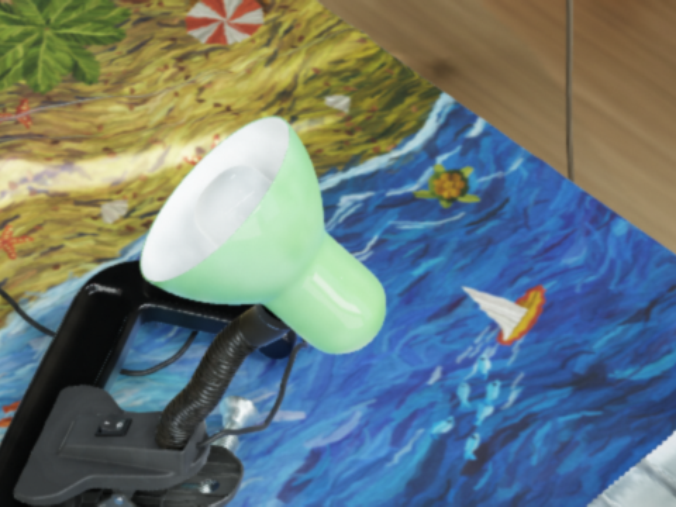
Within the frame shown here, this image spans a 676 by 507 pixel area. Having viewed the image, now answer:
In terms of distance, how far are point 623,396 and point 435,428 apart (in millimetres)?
119

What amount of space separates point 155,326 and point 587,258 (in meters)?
0.281

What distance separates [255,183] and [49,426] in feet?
0.896

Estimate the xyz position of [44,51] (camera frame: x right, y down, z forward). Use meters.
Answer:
(-0.201, -0.138, 2.487)

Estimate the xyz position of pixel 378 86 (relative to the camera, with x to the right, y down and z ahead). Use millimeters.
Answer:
(27, -113, 2454)

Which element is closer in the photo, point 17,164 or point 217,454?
point 217,454

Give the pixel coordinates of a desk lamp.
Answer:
(95, 468)

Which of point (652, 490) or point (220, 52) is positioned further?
point (220, 52)

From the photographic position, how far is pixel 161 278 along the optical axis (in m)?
2.003

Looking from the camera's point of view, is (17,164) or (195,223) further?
(17,164)

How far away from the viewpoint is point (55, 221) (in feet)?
7.751

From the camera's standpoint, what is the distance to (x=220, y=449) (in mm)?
2169

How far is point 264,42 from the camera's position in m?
2.481

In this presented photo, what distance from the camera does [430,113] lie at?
7.971 feet

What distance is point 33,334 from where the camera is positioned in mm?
2288

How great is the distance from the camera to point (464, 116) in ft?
7.968

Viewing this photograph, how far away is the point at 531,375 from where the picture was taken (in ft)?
7.395

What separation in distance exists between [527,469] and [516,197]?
240 mm
